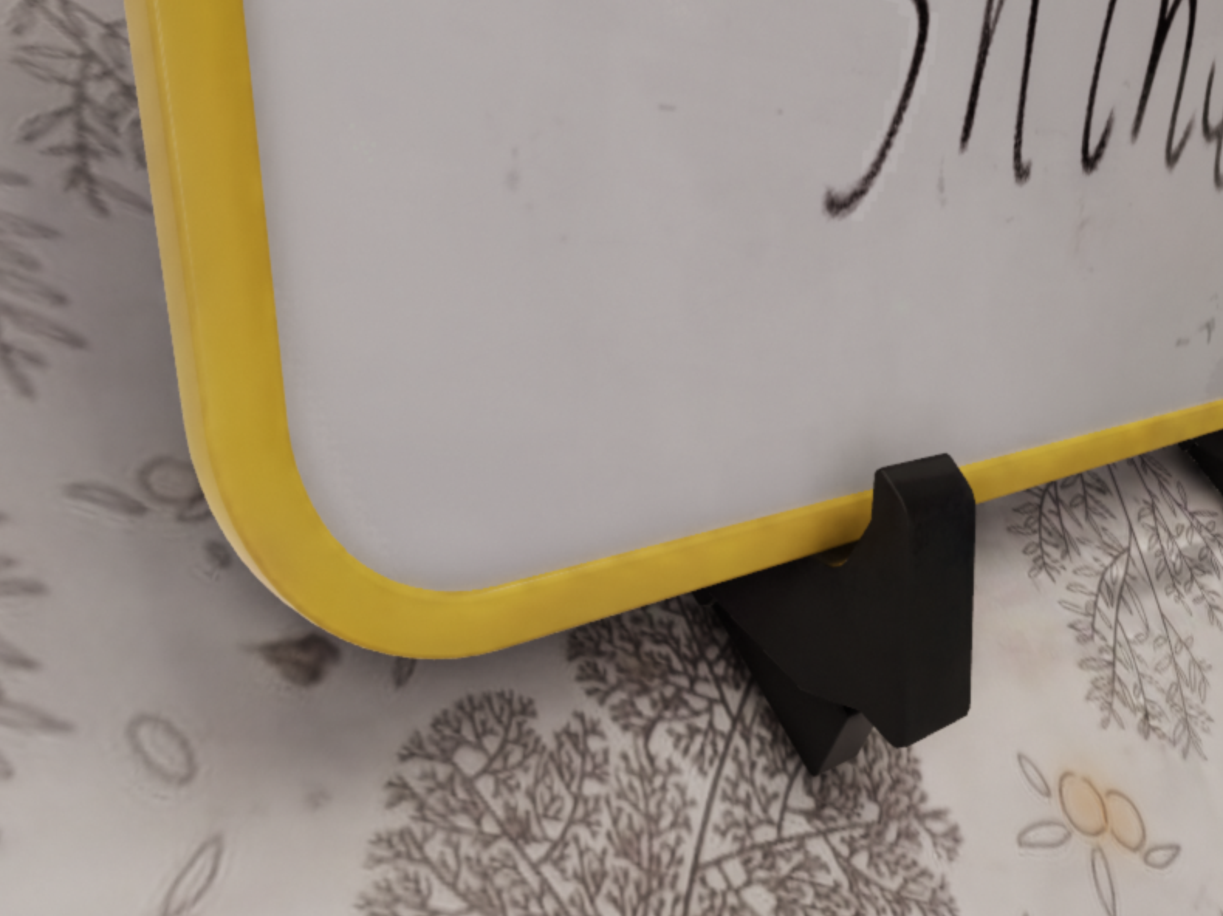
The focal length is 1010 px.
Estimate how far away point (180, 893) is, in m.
0.09
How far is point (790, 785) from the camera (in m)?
0.12
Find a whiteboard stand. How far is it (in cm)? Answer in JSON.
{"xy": [889, 599], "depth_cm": 10.7}
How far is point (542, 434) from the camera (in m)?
0.09
